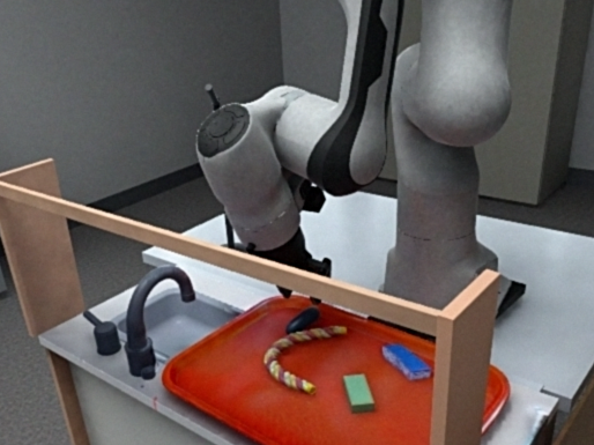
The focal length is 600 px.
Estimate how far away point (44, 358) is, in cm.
226.7
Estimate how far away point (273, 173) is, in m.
0.71
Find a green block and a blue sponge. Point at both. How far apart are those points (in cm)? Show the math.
Green block: at (362, 398), depth: about 76.4 cm
Blue sponge: at (402, 355), depth: about 83.8 cm
Offset in the image plane: about 8.2 cm
Depth offset = 83.8 - 76.4 = 7.4 cm
Straight-line distance = sqrt(offset in the image plane^2 + depth offset^2) = sqrt(8.2^2 + 7.4^2) = 11.0 cm
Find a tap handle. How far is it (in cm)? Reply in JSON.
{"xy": [103, 336], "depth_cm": 91.9}
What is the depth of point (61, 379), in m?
1.05
